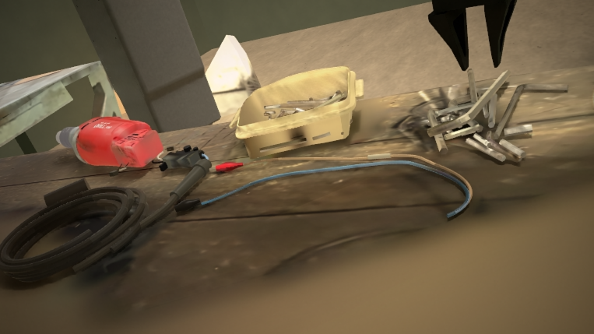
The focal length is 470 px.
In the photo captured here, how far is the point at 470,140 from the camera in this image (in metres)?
0.48

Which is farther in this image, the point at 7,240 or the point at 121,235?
the point at 7,240

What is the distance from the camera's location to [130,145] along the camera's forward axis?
66.5 centimetres

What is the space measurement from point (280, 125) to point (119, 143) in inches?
10.14

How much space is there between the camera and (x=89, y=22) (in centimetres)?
101.0

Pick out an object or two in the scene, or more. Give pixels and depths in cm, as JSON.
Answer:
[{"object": "black trigger switch", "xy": [182, 159], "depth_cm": 64.3}, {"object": "hex key", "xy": [485, 100], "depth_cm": 52.8}, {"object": "red drill motor housing", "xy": [118, 142], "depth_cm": 68.7}, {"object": "grey gear case", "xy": [66, 135], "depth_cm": 82.2}]

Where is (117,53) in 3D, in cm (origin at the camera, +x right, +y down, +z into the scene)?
(-37.6, -23.7, 98.2)

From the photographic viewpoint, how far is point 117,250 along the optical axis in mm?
502

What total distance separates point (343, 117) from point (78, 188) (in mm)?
369

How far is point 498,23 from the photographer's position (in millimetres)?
464

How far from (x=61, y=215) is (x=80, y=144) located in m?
0.17

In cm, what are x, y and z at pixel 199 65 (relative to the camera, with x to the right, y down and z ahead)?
(-21.8, -22.8, 105.1)

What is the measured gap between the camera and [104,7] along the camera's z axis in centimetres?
91.1

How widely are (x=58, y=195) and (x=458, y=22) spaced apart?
54.7 centimetres

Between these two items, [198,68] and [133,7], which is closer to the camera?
[133,7]

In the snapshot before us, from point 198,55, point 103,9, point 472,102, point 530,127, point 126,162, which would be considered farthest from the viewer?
point 198,55

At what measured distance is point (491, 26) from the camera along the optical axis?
1.539ft

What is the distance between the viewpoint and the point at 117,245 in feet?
1.65
